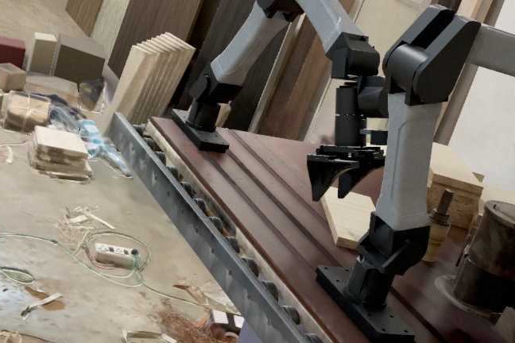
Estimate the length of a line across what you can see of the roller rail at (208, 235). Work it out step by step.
Real size ≈ 7.0 cm
Opposite edges: (192, 249), (222, 224)
Apparent size = √((222 - 192)² + (249 - 224)²) = 39 px
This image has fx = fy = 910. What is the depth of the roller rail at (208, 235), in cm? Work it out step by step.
Distance = focal length · real size / apparent size = 910 · 7.0 / 39 = 163.3 cm
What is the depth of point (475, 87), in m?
2.89
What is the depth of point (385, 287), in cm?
135.9
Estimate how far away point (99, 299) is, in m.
3.20
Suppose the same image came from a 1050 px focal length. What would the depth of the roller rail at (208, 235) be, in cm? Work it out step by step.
Distance = focal length · real size / apparent size = 1050 · 7.0 / 39 = 188.5 cm
